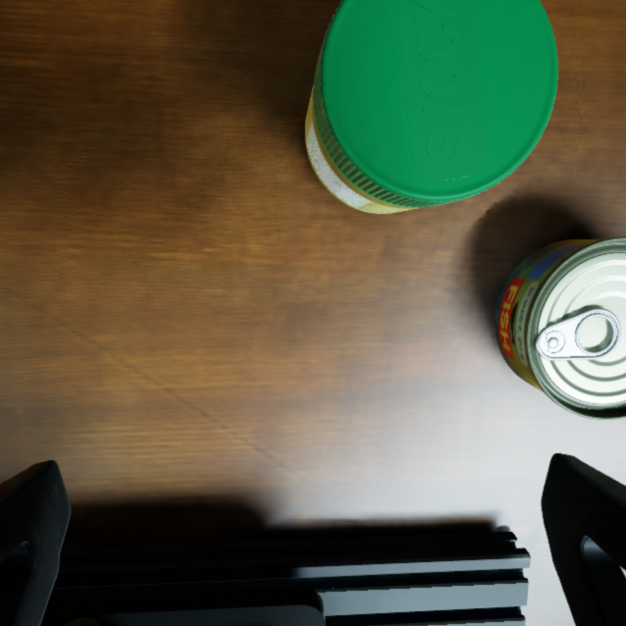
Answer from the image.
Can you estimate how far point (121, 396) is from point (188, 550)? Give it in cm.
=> 8.1
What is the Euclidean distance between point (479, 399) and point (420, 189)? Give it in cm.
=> 13.6
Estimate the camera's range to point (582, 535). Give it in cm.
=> 8.7
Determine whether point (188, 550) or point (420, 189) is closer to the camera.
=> point (420, 189)
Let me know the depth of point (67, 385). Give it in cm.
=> 22.1
